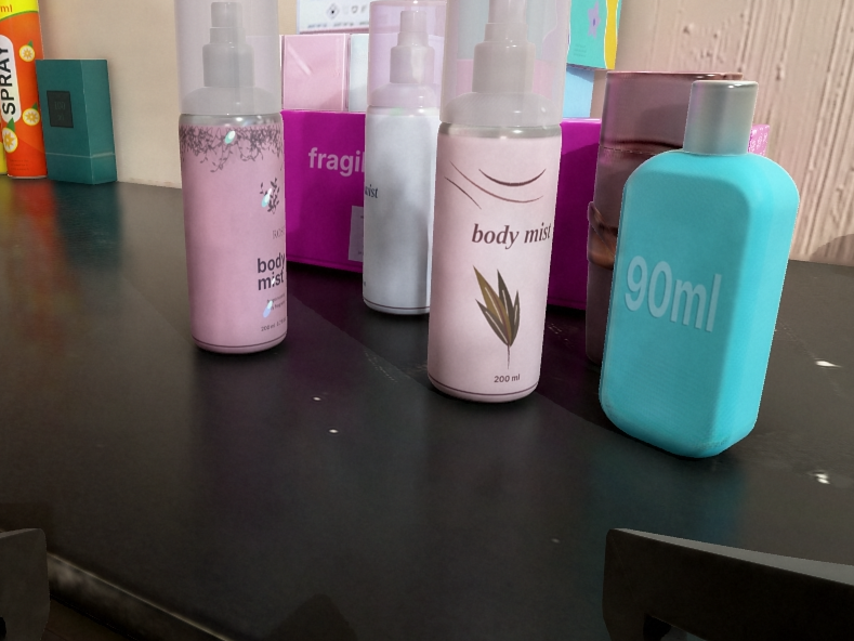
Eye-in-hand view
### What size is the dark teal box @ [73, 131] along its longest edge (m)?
0.142 m.

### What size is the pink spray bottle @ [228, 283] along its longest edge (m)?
0.119 m.

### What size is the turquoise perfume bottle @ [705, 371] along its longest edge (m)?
0.112 m.

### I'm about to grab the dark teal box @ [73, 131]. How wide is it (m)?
0.089 m.

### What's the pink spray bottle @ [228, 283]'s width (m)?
0.051 m.

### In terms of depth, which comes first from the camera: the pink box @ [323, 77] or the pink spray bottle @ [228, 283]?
The pink spray bottle.

